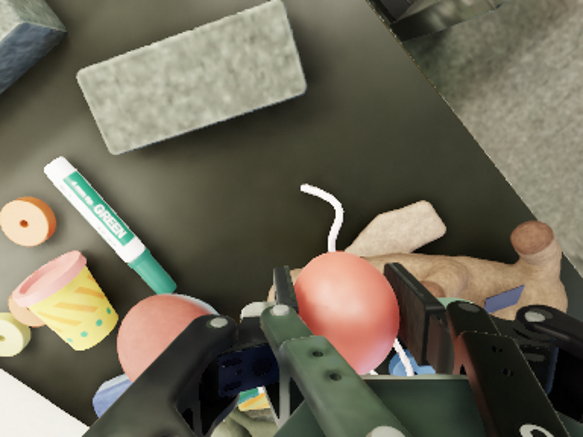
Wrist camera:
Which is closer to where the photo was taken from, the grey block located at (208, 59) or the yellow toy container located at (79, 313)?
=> the grey block
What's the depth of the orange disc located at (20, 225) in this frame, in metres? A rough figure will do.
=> It's about 0.28 m away.
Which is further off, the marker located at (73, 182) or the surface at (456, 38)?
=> The surface at (456, 38) lies farther out.
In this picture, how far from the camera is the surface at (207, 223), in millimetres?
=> Close to 295 mm.
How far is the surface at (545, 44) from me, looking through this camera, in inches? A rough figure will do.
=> Its depth is about 37 in.
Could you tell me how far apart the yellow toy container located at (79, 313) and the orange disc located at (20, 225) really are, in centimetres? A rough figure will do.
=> roughly 8 cm
